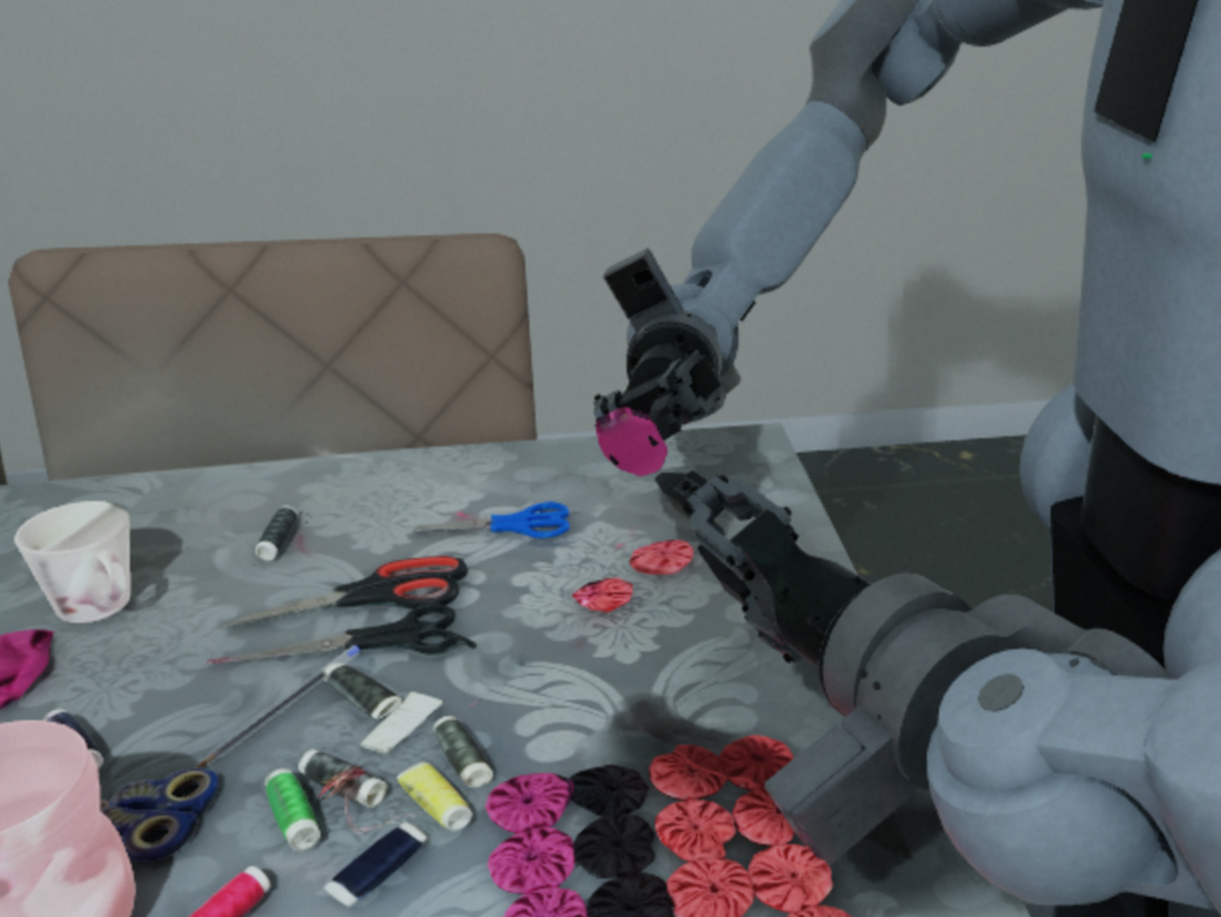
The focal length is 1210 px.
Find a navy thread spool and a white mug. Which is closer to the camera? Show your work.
Navy thread spool: at (372, 865), depth ~ 69.4 cm
White mug: at (59, 542), depth ~ 91.0 cm
Compare the depths: 69.4 < 91.0
Closer: navy thread spool
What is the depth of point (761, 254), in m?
1.037
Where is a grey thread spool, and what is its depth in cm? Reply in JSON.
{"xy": [335, 780], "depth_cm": 73.6}
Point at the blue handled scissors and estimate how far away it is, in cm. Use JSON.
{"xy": [128, 816], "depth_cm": 71.8}
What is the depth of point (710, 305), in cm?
102.2
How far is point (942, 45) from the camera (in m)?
1.099
